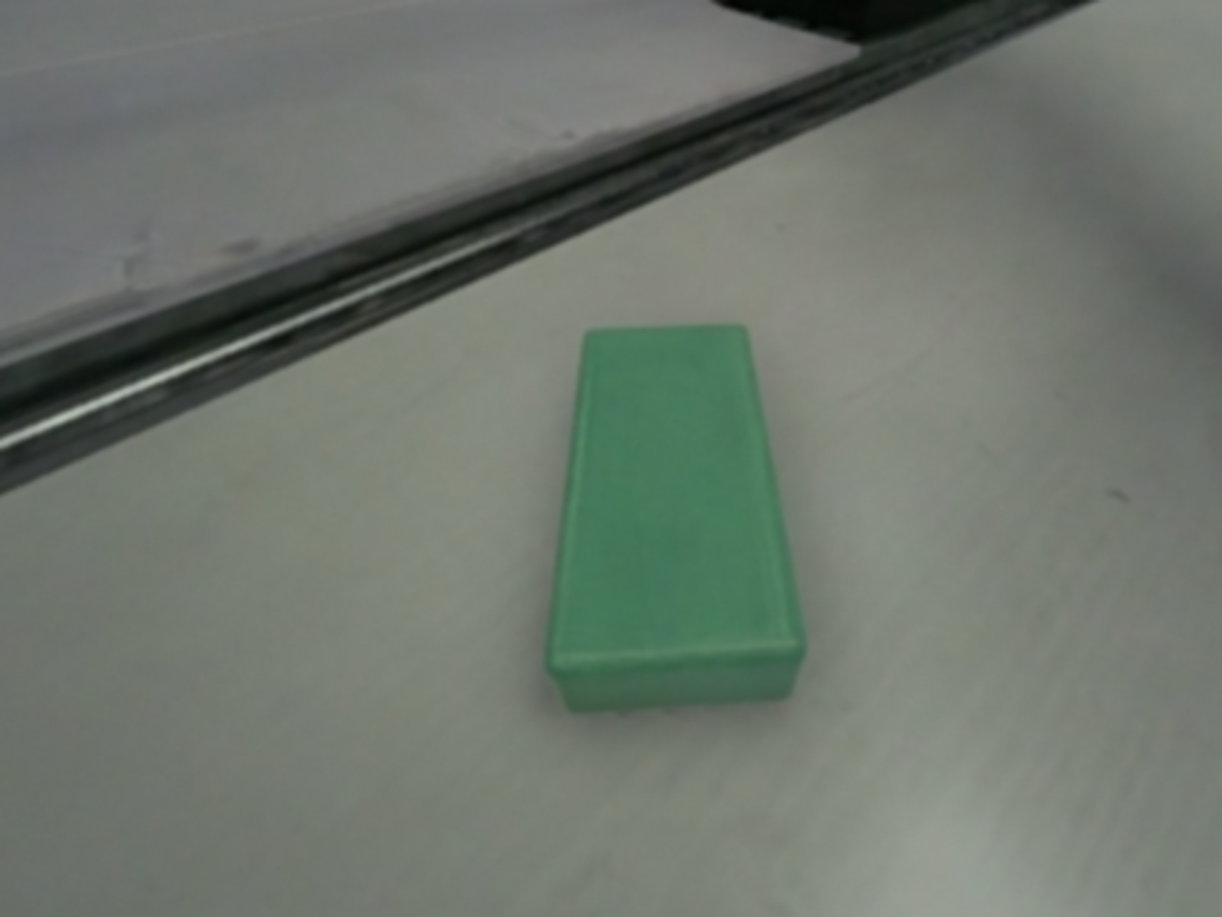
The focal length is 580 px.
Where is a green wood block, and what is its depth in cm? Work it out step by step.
Pixel: (631, 536)
Edge pixels: (560, 522), (782, 513)
Apparent size = √((782 − 560)² + (522 − 513)²) = 222 px
Real size ≈ 2.9 cm
Distance from the camera = focal length × real size ÷ apparent size = 580 × 2.9 ÷ 222 = 7.6 cm
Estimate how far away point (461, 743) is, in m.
0.073
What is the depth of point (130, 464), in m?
0.104
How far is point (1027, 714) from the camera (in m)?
0.076
